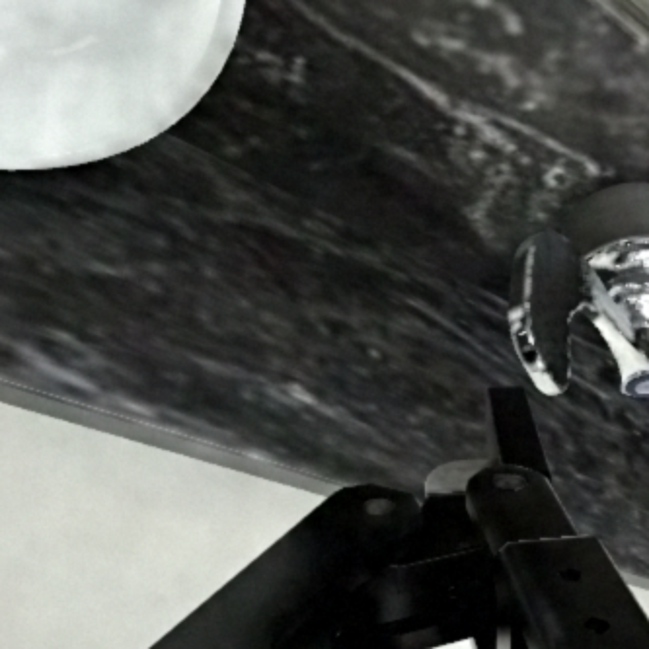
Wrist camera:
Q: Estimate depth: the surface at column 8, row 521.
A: That's 22.7 centimetres.
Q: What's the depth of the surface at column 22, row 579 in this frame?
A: 22.2 centimetres from the camera.
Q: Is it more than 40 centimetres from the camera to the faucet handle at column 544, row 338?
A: no
